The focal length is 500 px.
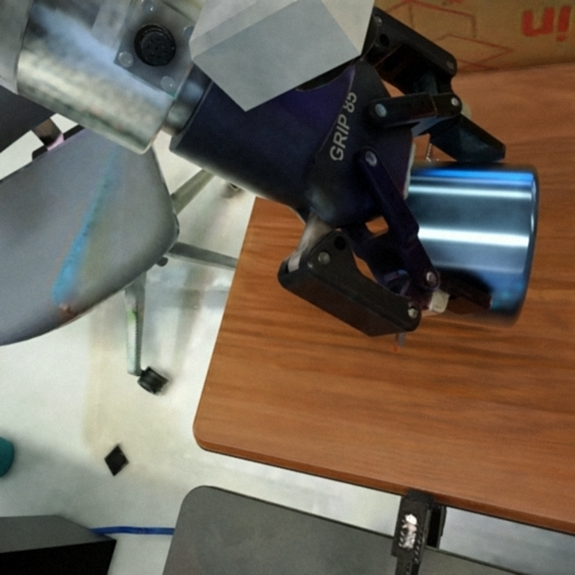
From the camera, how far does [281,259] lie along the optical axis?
1.389ft

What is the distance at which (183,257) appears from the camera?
51.76 inches

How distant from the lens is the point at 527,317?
1.099 ft

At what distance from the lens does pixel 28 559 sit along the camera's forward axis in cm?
99.2

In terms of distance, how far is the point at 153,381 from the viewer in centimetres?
130.1

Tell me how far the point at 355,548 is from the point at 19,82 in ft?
1.071

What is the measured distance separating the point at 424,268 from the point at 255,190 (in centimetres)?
8.0

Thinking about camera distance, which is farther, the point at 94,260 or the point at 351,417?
the point at 94,260

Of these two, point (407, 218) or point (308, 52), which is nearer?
point (308, 52)

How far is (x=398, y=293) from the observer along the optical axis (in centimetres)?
21.7

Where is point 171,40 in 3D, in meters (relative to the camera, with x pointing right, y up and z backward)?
(-0.034, 0.073, -0.147)

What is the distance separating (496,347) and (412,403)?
68 mm

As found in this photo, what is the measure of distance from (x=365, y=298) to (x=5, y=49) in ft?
0.482

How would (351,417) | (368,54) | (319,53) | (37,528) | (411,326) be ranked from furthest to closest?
(37,528), (351,417), (368,54), (411,326), (319,53)

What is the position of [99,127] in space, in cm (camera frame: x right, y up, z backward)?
(-6.8, 5.7, -17.9)

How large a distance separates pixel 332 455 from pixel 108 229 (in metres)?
0.740

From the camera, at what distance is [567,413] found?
1.000 ft

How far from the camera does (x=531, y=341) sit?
1.077 ft

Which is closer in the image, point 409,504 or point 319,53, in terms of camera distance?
point 319,53

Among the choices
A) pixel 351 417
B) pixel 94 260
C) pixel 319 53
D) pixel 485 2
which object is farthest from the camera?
pixel 94 260

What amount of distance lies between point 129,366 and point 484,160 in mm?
1165

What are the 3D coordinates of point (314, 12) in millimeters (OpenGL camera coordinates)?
(5, 53, -96)

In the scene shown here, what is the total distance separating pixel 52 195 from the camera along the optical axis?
1033 mm
